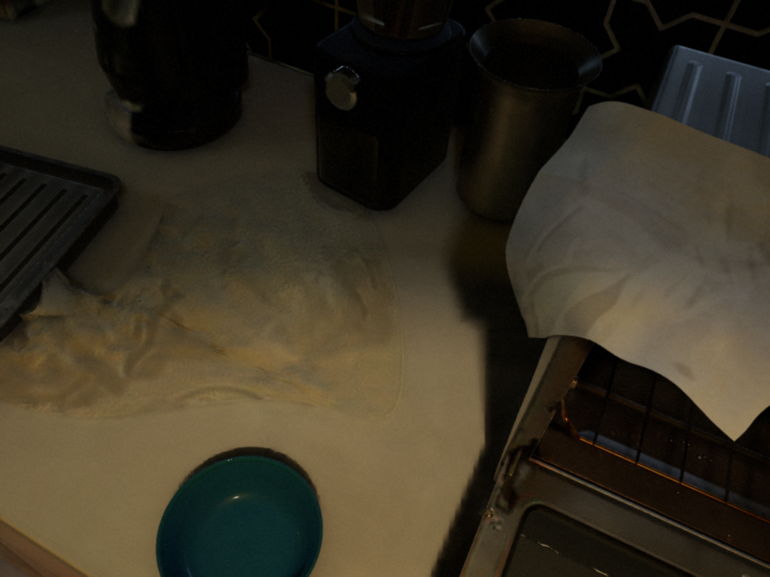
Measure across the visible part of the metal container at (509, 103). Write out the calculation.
True size ≈ 20.7 cm
Edge pixels: (460, 198), (552, 23)
Size in pixels = √((552 − 460)² + (198 − 23)²) = 198 px
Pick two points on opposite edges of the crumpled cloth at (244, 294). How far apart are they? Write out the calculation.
True size ≈ 34.3 cm
Edge pixels: (41, 292), (396, 296)
Size in pixels = √((396 − 41)² + (296 − 292)²) = 355 px
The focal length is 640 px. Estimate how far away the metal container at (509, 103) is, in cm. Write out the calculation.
Depth = focal length × true size / size in pixels = 640 × 20.7 / 198 = 66.9 cm
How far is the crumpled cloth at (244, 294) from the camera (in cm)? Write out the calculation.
Depth = focal length × true size / size in pixels = 640 × 34.3 / 355 = 61.8 cm
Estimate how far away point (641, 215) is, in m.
0.36
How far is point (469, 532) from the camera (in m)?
0.51
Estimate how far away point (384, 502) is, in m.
0.52
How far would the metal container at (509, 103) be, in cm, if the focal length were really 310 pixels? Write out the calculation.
Depth = focal length × true size / size in pixels = 310 × 20.7 / 198 = 32.4 cm
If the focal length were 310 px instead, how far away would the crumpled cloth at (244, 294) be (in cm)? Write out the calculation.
Depth = focal length × true size / size in pixels = 310 × 34.3 / 355 = 30.0 cm
